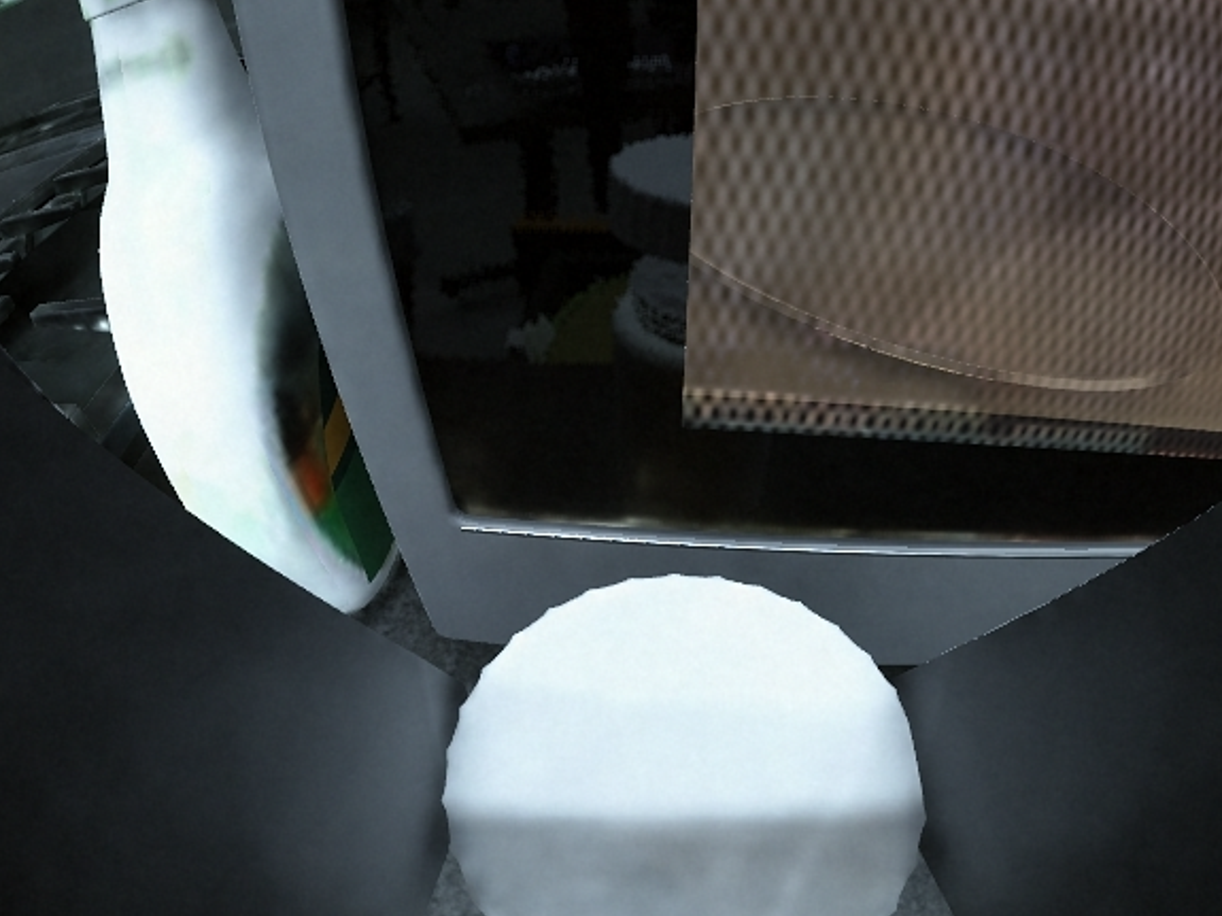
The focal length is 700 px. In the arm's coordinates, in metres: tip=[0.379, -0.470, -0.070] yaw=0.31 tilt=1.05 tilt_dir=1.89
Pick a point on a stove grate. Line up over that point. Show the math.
Stove grate: at (64, 207)
Where the gripper would land: (665, 787)
Offset right in the picture ≈ -0.331 m
Offset up in the picture ≈ 0.269 m
Picture right, in the arm's axes = (cos(yaw), sin(yaw)) = (cos(0.31), sin(0.31)) = (0.952, 0.305)
Picture up, in the arm's axes = (-sin(yaw), cos(yaw)) = (-0.305, 0.952)
Move = offset right * picture right + offset up * picture up = -0.331 * (0.952, 0.305) + 0.269 * (-0.305, 0.952) = (-0.397, 0.155) m
Target = tip + move = (0.379, -0.470) + (-0.397, 0.155) = (-0.018, -0.315) m
Distance to move = sqrt((-0.397)^2 + 0.155^2) = 0.426 m
Lined up to begin with (within 0.02 m)? 0.426 >= 0.02, so no
